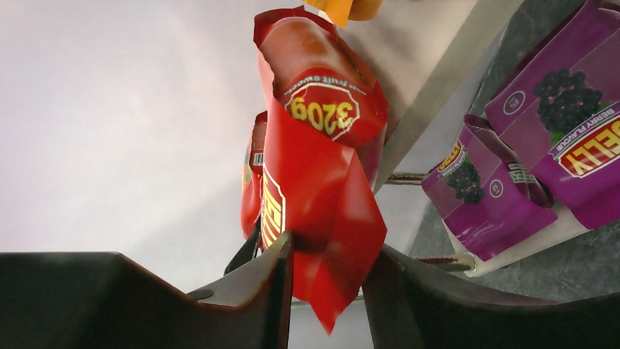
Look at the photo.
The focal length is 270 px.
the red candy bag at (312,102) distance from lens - 4 inches
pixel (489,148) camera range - 14 inches
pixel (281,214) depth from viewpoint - 5 inches
